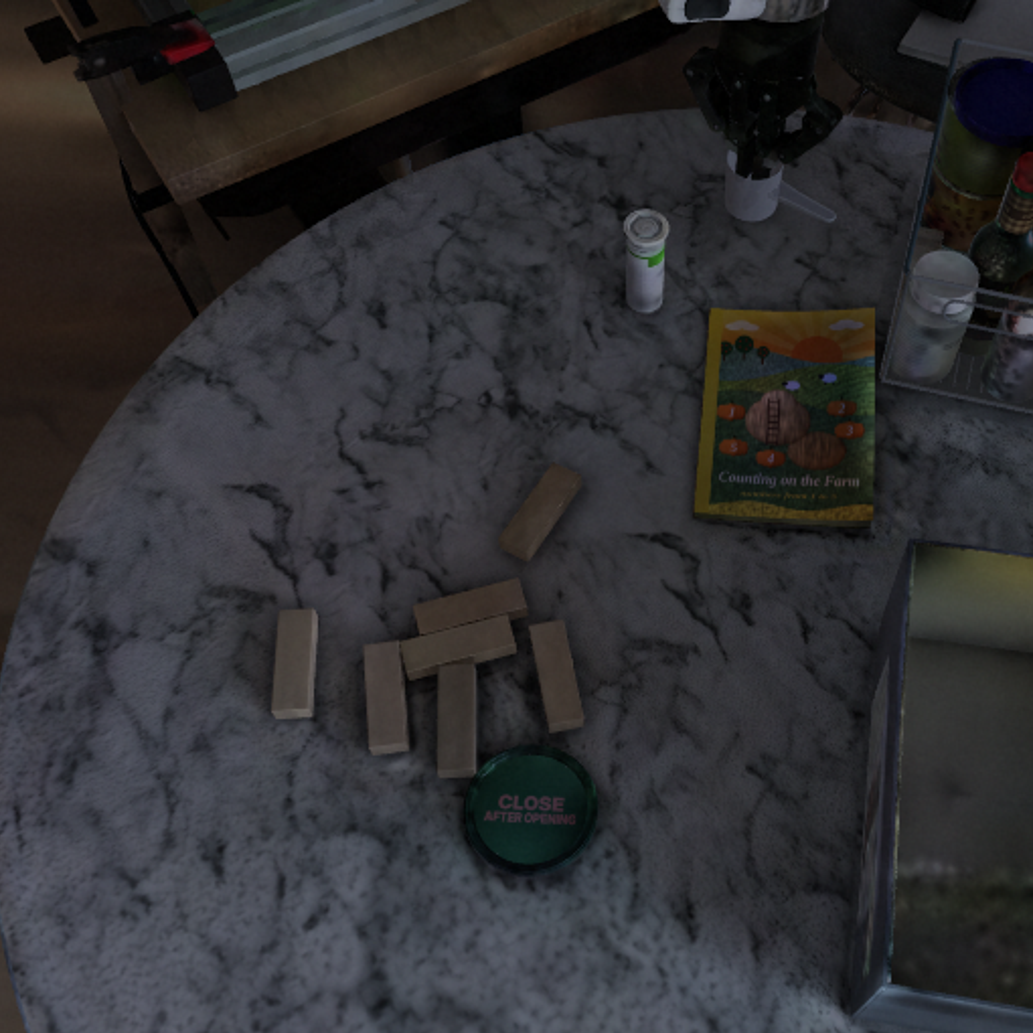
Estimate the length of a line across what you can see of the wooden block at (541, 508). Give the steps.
Physical span ≈ 7.6 cm
Endpoints: (511, 552), (569, 469)
Span in pixels = √((569 - 511)² + (552 - 469)²) = 101 px
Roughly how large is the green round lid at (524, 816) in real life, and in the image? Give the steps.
Physical span ≈ 8.7 cm
Endpoints: (483, 858), (579, 762)
Span in pixels = √((579 - 483)² + (858 - 762)²) = 136 px
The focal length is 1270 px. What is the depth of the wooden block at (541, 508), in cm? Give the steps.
Distance = focal length · physical span / span in pixels = 1270 · 7.6 / 101 = 95.6 cm
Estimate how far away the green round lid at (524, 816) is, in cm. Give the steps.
Distance = focal length · physical span / span in pixels = 1270 · 8.7 / 136 = 81.2 cm
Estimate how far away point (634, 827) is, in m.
0.82
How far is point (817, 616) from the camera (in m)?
0.89
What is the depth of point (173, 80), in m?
1.17
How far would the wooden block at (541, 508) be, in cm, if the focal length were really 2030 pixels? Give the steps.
Distance = focal length · physical span / span in pixels = 2030 · 7.6 / 101 = 152.8 cm
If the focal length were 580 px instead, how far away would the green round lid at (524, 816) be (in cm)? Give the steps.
Distance = focal length · physical span / span in pixels = 580 · 8.7 / 136 = 37.1 cm
